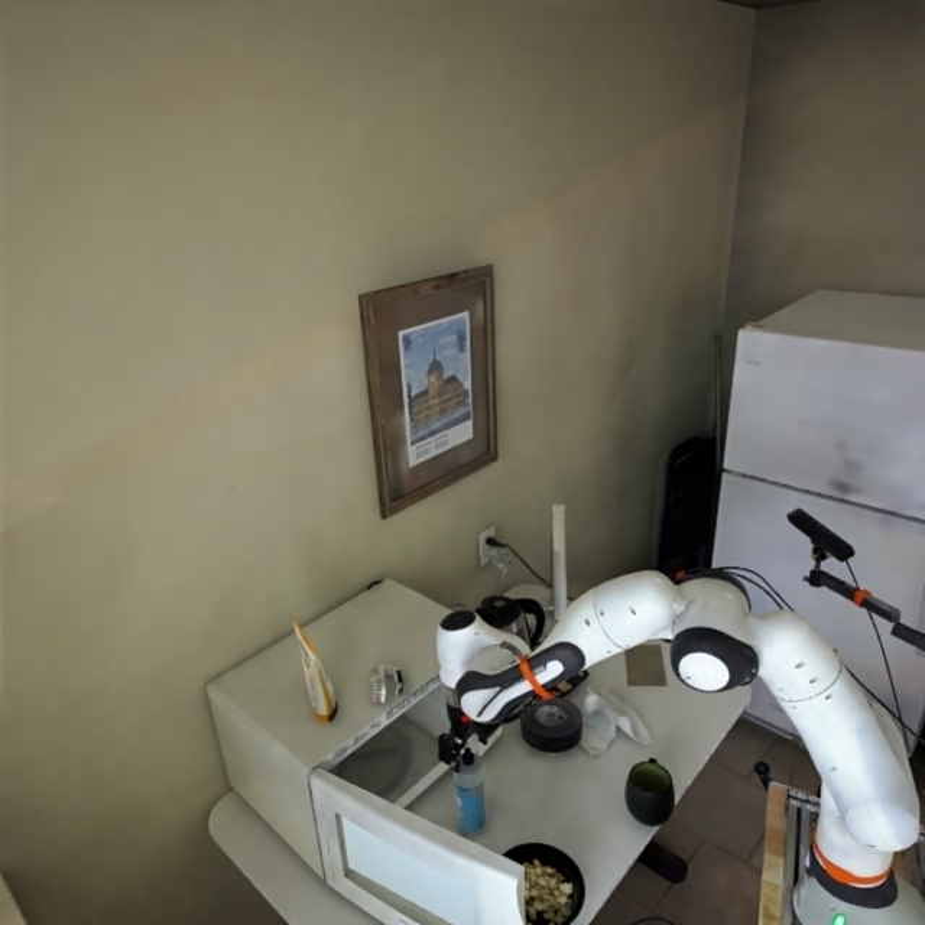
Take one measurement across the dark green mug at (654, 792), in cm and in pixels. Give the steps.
Real span ≈ 10.3 cm
Edges: (624, 792), (674, 792)
Apparent span = 674 − 624 = 50 px
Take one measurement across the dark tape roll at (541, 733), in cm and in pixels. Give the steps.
Real span ≈ 14.9 cm
Edges: (520, 724), (582, 724)
Apparent span = 582 − 520 = 62 px
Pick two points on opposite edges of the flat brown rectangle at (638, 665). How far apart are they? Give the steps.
Real span ≈ 10.6 cm
Edges: (625, 667), (663, 664)
Apparent span = √((663 − 625)² + (667 − 664)²) = 38 px
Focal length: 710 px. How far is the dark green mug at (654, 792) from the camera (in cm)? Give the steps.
Distance from the camera = focal length × real span ÷ apparent span = 710 × 10.3 ÷ 50 = 146.3 cm
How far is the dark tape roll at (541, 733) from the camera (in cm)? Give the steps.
Distance from the camera = focal length × real span ÷ apparent span = 710 × 14.9 ÷ 62 = 170.6 cm
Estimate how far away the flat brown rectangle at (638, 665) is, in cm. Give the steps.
Distance from the camera = focal length × real span ÷ apparent span = 710 × 10.6 ÷ 38 = 198.1 cm
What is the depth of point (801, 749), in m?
2.627
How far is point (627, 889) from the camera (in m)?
2.172
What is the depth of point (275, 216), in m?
1.392
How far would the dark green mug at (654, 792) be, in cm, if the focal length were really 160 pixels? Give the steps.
Distance from the camera = focal length × real span ÷ apparent span = 160 × 10.3 ÷ 50 = 33.0 cm
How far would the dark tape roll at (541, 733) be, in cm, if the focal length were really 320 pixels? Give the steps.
Distance from the camera = focal length × real span ÷ apparent span = 320 × 14.9 ÷ 62 = 76.9 cm
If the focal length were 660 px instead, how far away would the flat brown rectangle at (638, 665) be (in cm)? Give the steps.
Distance from the camera = focal length × real span ÷ apparent span = 660 × 10.6 ÷ 38 = 184.1 cm
